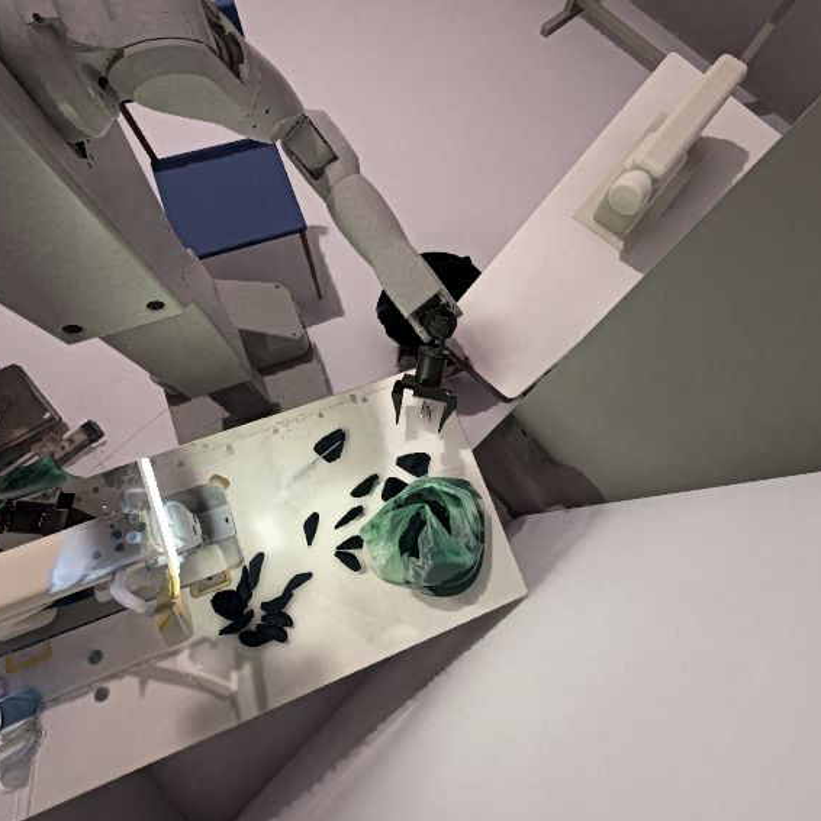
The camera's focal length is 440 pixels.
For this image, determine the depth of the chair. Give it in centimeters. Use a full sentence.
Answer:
The photo places the chair at a depth of 140 cm.
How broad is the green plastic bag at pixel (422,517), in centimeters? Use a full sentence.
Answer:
For the green plastic bag at pixel (422,517), the width is 24 cm.
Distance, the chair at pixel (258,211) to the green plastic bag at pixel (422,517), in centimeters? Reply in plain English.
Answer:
Straight-line distance, the chair at pixel (258,211) to the green plastic bag at pixel (422,517): 113 cm.
